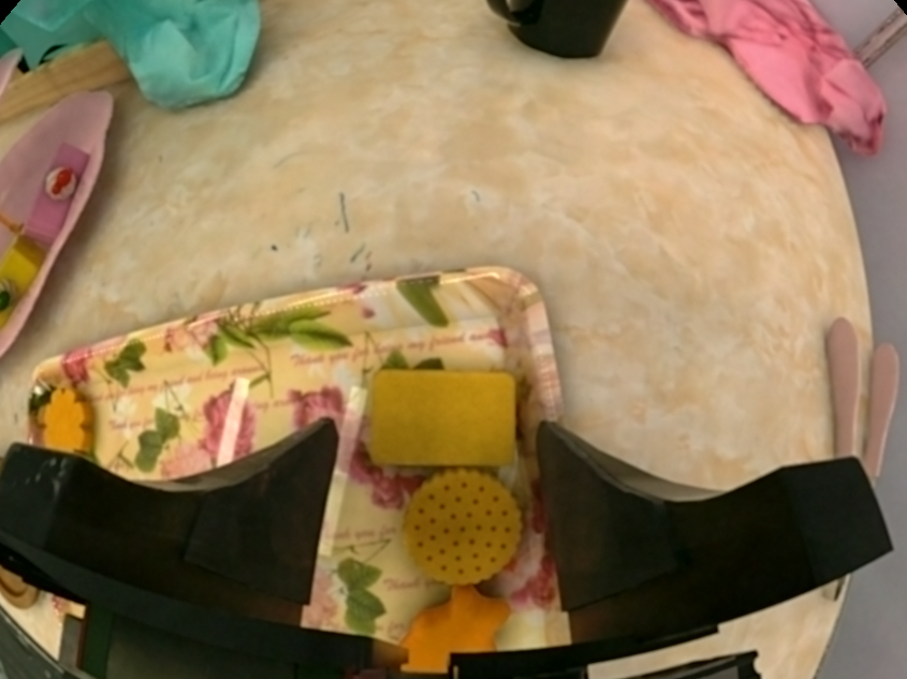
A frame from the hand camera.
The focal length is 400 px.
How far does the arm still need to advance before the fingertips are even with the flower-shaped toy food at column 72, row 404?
0.6 cm.

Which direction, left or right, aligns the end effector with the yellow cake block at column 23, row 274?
Left.

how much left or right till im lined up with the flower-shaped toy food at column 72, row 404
Left by 20.3 cm.

